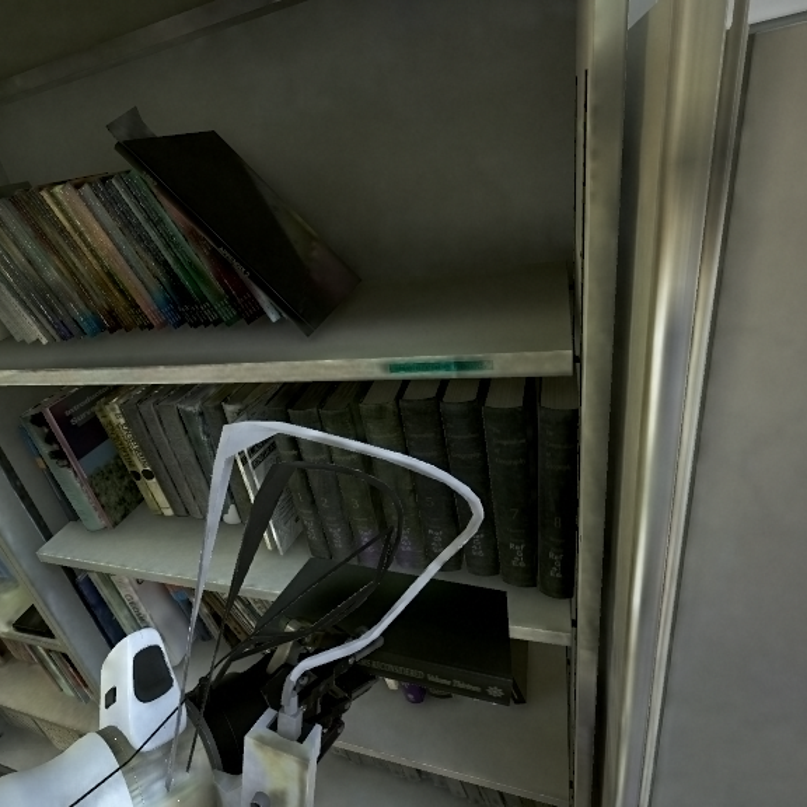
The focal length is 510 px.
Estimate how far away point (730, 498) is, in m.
0.348
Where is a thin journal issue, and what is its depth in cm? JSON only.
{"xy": [161, 300], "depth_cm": 75.6}
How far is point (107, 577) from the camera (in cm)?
109.0
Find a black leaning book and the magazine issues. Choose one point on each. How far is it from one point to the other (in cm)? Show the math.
Black leaning book: pixel (171, 163), depth: about 62.3 cm
Magazine issues: pixel (46, 234), depth: about 76.2 cm
Offset across the image: about 23.4 cm
Depth offset = 76.2 - 62.3 = 13.9 cm
Distance = sqrt(offset across the image^2 + depth offset^2) = sqrt(23.4^2 + 13.9^2) = 27.2 cm
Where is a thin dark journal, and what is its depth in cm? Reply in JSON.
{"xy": [184, 303], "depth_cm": 74.3}
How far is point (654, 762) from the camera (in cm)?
50.7
